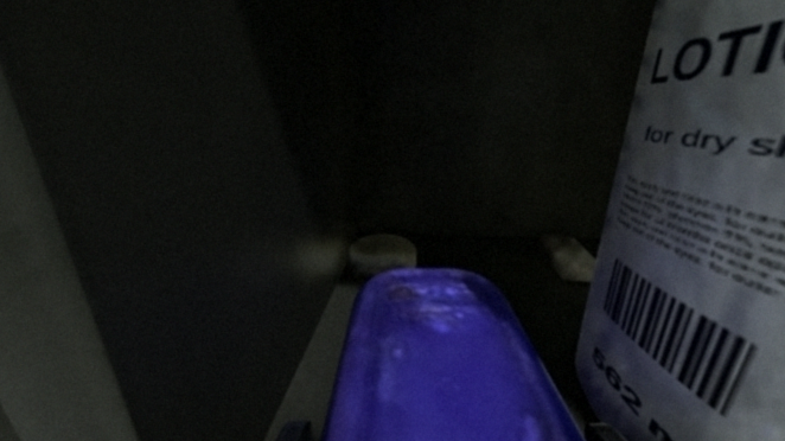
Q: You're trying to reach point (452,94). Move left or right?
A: Right.
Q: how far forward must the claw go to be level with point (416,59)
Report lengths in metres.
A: 0.12 metres ahead.
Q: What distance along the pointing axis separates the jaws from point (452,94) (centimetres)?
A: Around 12 centimetres to go.
